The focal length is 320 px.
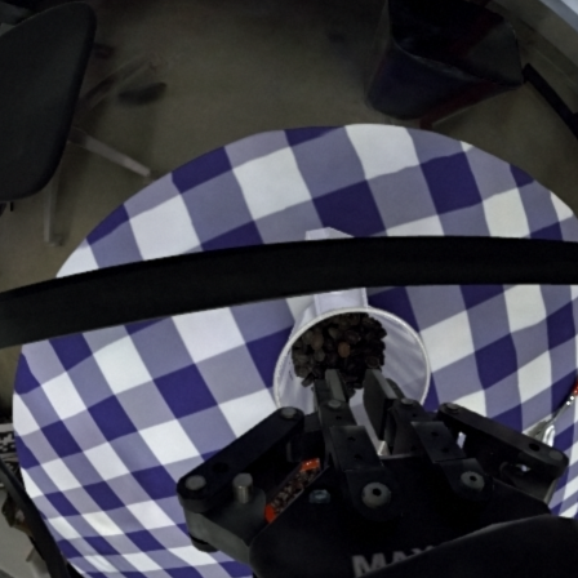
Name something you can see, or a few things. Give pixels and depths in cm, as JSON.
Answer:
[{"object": "waste bin", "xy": [413, 76], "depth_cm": 60.2}, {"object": "desk chair", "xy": [45, 72], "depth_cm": 43.4}]

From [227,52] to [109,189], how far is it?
1.932 feet

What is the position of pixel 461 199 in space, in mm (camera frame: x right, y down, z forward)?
(134, -74, 225)

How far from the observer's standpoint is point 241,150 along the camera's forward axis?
0.724 feet

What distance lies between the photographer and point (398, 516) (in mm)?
55

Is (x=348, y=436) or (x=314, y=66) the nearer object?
(x=348, y=436)

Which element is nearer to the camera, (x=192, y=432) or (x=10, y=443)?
(x=192, y=432)

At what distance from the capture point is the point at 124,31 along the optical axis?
0.83 m

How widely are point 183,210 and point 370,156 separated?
0.14 metres

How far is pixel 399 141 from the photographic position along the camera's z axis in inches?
8.64

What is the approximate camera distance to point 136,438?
0.26 metres

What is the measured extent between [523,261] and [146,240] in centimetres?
24.7

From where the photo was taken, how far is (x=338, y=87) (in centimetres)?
88.7

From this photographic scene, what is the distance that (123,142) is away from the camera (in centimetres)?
90.5

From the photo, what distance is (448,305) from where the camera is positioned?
237 mm

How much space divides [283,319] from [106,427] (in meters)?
0.20

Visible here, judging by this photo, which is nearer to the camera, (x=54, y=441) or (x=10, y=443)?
(x=54, y=441)

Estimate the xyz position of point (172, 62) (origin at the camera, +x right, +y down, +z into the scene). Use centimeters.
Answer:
(-39.1, -77.3, 86.5)
